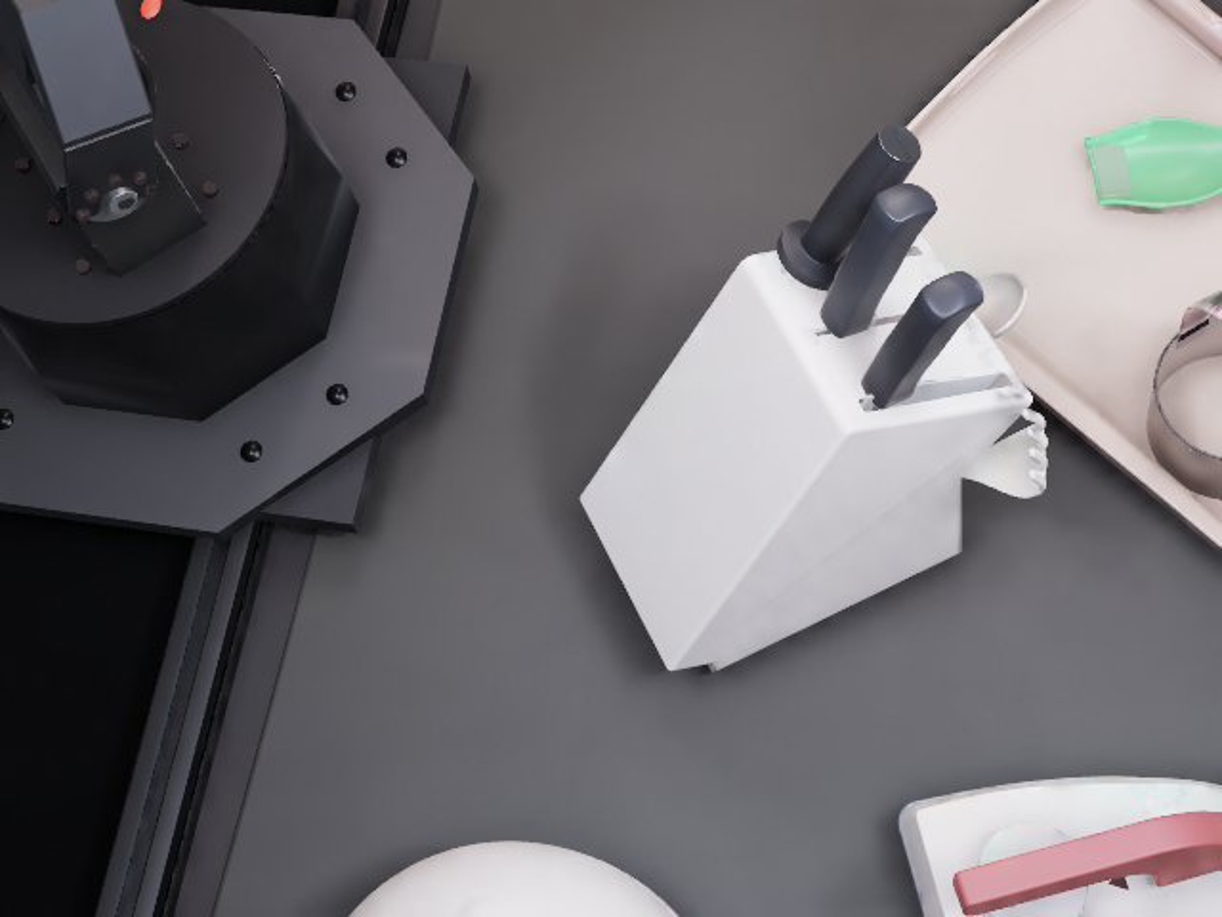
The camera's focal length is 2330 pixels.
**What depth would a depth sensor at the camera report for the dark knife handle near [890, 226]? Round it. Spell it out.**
sixty-four centimetres

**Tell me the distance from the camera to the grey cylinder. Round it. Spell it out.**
seventy-six centimetres

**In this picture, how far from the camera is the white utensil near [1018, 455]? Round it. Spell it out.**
seventy-one centimetres

